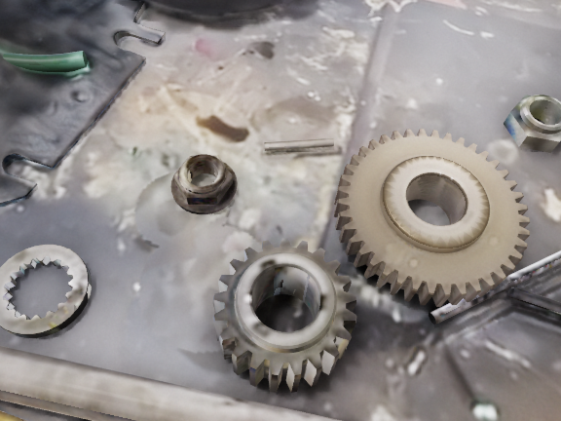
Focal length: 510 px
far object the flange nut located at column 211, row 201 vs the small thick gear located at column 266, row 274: The flange nut
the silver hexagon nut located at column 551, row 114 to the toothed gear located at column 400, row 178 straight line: 2.9 inches
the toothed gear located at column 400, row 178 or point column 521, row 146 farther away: Point column 521, row 146
